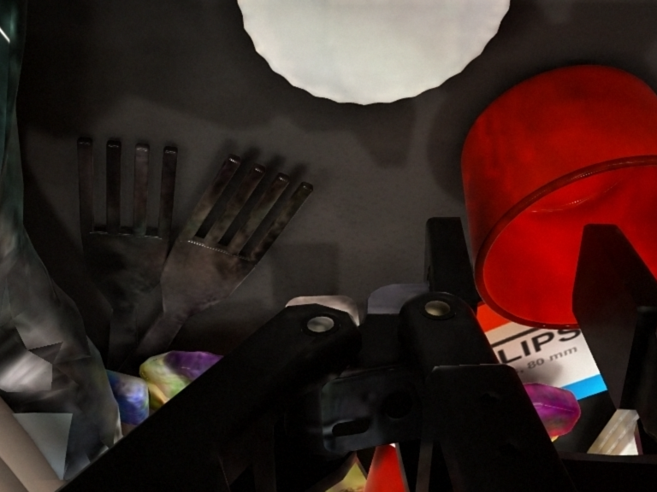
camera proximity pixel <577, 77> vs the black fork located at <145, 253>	Pixel <577, 77>.
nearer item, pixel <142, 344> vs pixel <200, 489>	Pixel <200, 489>.
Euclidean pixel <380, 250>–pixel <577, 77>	3.0 inches.
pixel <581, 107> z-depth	6.5 inches.
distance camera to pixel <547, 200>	8.2 inches.
